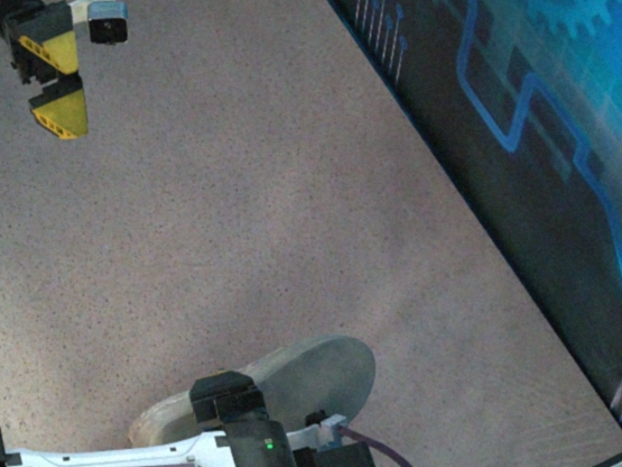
Relative to the camera, the spot at (474,313) sits at a depth of 5 ft.
Along the camera's viewing axis, the spot at (535,318) is 5 ft out.
In terms of distance to the camera, between the spot at (95,17) and the spot at (224,85) the larger belongs to the spot at (224,85).
The distance from the spot at (95,17) to the spot at (118,226) is 1 ft.
From the look of it, the spot at (118,226) is 6 ft from the camera.
Measured from the camera, the spot at (242,412) is 4 ft away.
